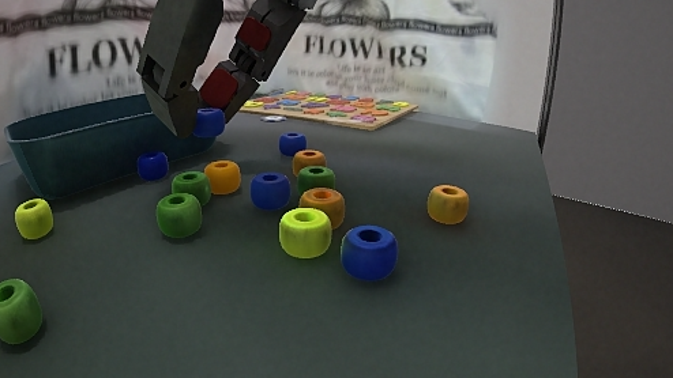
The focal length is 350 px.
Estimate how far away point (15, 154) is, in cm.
16.8
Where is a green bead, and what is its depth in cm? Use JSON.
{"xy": [17, 324], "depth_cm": 8.1}
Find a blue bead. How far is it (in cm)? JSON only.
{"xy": [215, 120], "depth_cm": 24.7}
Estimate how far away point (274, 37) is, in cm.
25.3
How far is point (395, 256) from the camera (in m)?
0.17
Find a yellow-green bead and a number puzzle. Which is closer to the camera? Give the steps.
Yellow-green bead: at (311, 234), depth: about 17.2 cm
Number puzzle: at (371, 118), depth: about 49.6 cm
Compare the depths: 17.2 < 49.6
Closer to the camera: yellow-green bead
